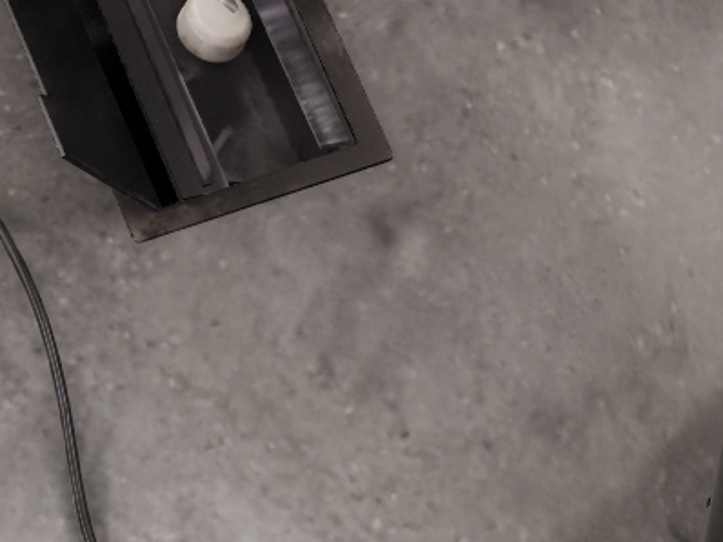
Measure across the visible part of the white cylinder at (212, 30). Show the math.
True size ≈ 3.7 cm
Opposite edges: (178, 30), (250, 30)
Size in the image = 250 - 178 = 72 px
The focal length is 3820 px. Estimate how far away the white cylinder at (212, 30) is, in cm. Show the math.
Distance = focal length * true size / size in the image = 3820 * 3.7 / 72 = 196.3 cm
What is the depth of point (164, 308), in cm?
186.6
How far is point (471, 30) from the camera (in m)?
1.92
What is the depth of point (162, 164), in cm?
198.1
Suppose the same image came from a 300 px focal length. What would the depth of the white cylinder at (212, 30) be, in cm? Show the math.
Distance = focal length * true size / size in the image = 300 * 3.7 / 72 = 15.4 cm
